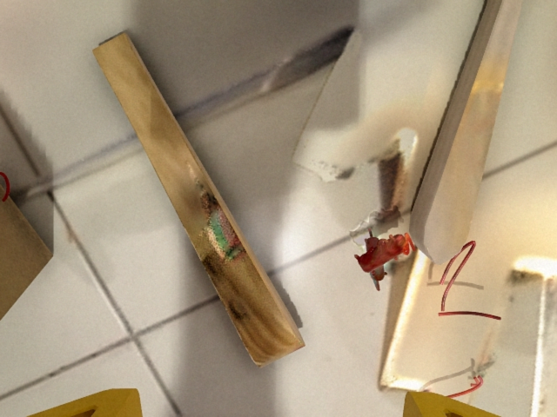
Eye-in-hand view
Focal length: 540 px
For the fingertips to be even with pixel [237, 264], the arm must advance 0.162 meters.
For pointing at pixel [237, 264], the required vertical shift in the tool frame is down.
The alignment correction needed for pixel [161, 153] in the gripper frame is 0.059 meters left and 0.020 meters down.
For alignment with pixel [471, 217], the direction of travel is right.
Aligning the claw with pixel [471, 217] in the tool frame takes 0.095 meters right and 0.050 meters down.
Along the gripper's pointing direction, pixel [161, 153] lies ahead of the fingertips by 0.180 meters.
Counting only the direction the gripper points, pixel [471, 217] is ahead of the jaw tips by 0.170 meters.
